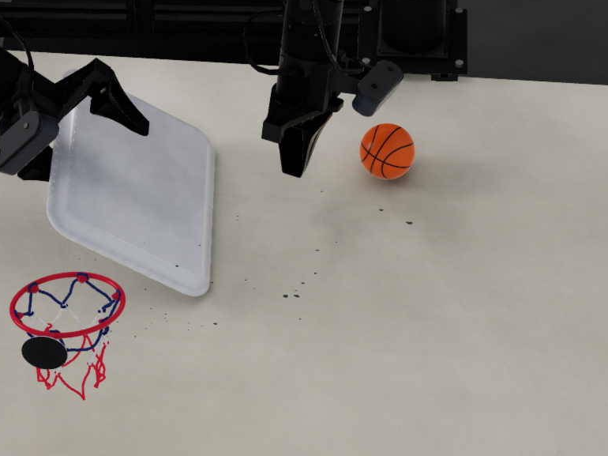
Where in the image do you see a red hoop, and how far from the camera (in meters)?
(52, 350), 2.312 meters

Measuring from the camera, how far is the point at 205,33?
3.084 m

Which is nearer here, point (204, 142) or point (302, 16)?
point (302, 16)

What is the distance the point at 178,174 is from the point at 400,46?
1.072ft

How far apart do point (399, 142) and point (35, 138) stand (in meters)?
0.433

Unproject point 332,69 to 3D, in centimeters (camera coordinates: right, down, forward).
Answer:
(2.8, -16.0, 265.6)

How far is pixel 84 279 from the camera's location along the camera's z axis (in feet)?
7.906

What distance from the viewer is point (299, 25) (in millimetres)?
2632

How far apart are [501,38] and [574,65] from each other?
13.1 cm

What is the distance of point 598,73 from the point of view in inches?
163.36

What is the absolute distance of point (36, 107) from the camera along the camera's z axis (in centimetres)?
260.5

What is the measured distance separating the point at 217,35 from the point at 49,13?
0.652 ft

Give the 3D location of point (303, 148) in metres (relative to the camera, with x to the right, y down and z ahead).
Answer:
(0.000, -0.081, 2.709)

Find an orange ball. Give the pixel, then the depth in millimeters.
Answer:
[377, 154], 2794 millimeters

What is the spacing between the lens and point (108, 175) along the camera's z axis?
2.712 meters

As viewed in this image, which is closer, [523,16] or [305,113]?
[305,113]

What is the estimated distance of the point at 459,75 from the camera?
414.7 cm

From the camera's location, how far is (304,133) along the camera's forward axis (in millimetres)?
2691

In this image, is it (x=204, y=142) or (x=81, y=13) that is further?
(x=81, y=13)
